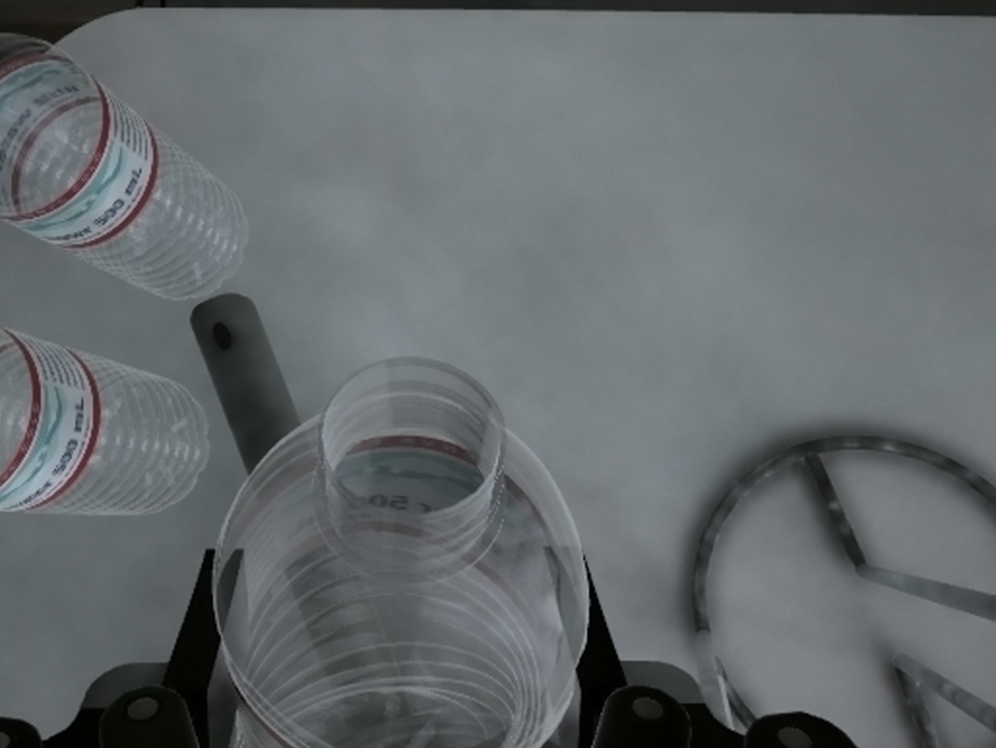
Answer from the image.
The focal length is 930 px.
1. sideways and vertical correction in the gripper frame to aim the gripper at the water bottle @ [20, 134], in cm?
It's 12.0 centimetres left and 6.9 centimetres up in the gripper's frame.
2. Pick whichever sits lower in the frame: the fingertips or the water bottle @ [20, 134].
In the frame, the fingertips appear lower than the water bottle @ [20, 134].
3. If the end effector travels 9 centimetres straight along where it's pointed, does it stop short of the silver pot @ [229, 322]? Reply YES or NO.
YES
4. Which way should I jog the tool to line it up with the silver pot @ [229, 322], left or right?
Left, I think.
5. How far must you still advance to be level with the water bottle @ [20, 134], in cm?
I'd say 14.0 centimetres.
